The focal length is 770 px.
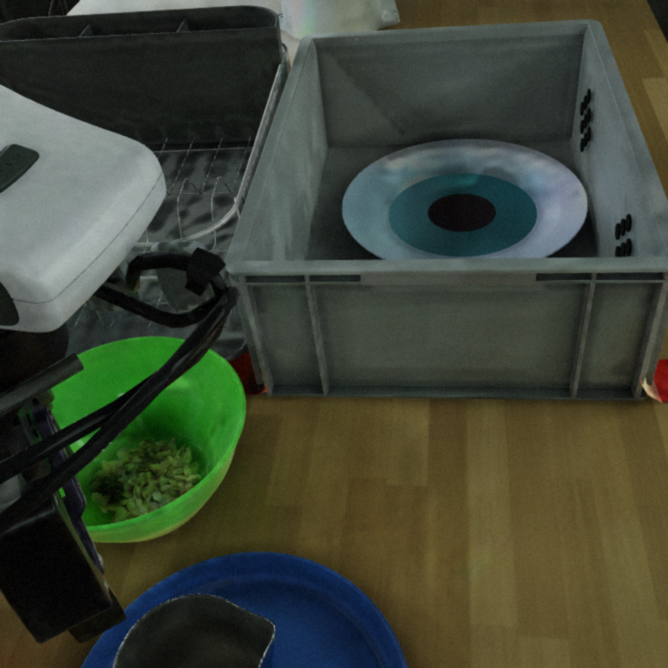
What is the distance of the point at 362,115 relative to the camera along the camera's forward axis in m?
0.823

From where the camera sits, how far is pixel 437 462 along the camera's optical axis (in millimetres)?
524

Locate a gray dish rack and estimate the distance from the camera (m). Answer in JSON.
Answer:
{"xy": [185, 246], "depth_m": 0.509}

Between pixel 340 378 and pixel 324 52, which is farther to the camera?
pixel 324 52

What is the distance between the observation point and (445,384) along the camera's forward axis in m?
0.569

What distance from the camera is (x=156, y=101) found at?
2.537 feet

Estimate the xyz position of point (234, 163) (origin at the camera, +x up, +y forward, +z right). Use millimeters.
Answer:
(176, 792, -103)

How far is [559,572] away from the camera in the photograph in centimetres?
45.5

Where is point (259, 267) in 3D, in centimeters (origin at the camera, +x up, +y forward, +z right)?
(4.4, 50.1, -4.9)

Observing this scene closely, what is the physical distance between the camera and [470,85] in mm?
788

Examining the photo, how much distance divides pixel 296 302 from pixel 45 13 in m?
1.255

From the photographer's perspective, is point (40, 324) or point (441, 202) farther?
point (441, 202)

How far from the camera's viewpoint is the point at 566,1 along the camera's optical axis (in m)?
1.111

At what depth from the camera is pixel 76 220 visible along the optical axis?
19.6 cm

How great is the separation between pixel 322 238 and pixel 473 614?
39.2 cm

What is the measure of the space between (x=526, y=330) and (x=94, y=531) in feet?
1.001

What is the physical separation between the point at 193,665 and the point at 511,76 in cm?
62.4

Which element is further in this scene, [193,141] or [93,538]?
[193,141]
